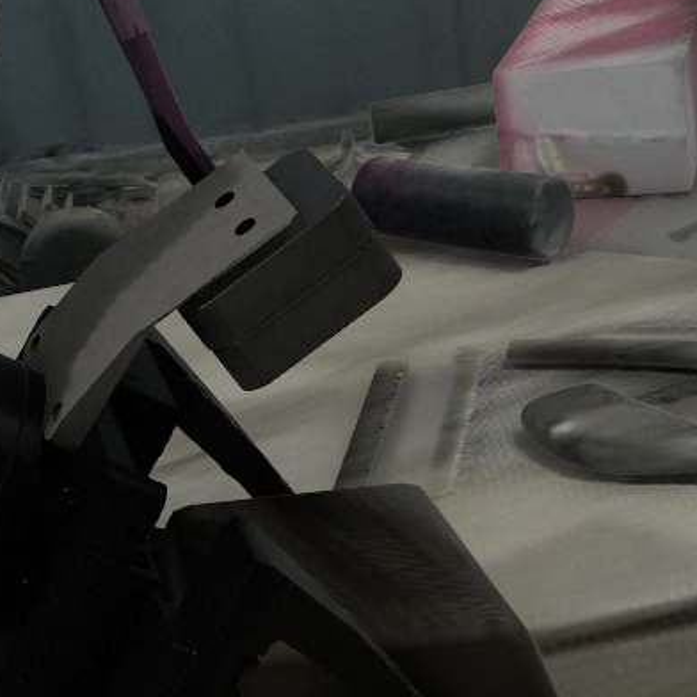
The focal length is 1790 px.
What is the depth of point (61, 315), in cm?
39.9
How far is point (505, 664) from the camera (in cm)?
39.3
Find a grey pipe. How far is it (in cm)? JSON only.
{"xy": [468, 102], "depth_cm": 99.6}
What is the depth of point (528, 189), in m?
0.698
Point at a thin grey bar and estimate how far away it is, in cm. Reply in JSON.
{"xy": [637, 349], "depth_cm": 60.7}
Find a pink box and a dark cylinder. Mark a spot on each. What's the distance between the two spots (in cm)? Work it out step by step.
Pink box: pixel (619, 54), depth ~ 78.7 cm
Dark cylinder: pixel (454, 214), depth ~ 71.8 cm
Difference in the image plane ~ 11.2 cm
Depth difference = 78.7 - 71.8 = 6.9 cm
Straight-line distance = sqrt(difference in the image plane**2 + depth difference**2) = sqrt(11.2**2 + 6.9**2) = 13.2 cm
